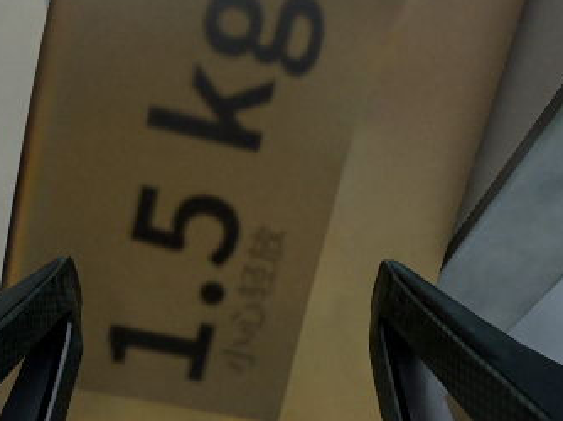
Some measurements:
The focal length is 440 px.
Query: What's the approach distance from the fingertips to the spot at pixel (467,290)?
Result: 3.6 centimeters
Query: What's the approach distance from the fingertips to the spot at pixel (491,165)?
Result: 4.5 centimeters
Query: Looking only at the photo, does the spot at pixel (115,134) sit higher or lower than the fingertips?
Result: higher
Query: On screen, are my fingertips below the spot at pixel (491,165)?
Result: yes
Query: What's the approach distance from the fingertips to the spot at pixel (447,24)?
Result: 7.4 centimeters
